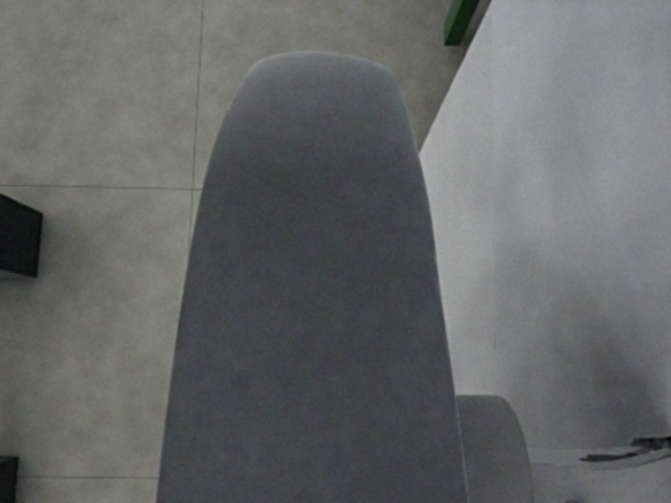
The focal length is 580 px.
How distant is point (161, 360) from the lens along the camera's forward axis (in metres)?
1.21

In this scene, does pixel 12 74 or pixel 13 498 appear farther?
pixel 12 74

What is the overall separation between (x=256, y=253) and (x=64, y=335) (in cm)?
126.3

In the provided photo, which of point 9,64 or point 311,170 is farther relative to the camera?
point 9,64

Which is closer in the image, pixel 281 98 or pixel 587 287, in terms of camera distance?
pixel 281 98

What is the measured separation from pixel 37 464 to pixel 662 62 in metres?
1.29

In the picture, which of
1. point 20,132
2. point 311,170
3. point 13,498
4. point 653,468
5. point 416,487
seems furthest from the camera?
point 20,132

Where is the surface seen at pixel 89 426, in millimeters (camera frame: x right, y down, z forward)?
(-499, 356, 1182)

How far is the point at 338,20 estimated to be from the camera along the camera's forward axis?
133.6 centimetres

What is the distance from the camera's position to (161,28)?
1.32 meters

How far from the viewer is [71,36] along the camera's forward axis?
1.32m

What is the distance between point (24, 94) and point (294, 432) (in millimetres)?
1447

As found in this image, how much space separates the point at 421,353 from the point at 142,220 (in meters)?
1.25

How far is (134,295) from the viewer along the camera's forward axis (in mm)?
1226

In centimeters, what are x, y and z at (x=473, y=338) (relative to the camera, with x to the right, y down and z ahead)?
(11.3, 7.1, 47.6)

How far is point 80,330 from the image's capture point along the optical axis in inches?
47.73

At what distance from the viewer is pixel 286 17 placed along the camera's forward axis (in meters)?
1.33

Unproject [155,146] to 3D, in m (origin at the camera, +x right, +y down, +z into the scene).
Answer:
(-0.396, -0.232, 1.279)

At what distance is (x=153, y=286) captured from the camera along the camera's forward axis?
4.036ft

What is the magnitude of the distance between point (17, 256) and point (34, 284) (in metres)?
0.10

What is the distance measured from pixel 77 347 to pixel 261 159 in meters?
1.24

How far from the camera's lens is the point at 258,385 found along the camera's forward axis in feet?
0.25

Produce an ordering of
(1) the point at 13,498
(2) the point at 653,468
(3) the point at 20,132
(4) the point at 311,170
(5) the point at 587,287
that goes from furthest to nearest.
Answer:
(3) the point at 20,132 → (1) the point at 13,498 → (5) the point at 587,287 → (2) the point at 653,468 → (4) the point at 311,170
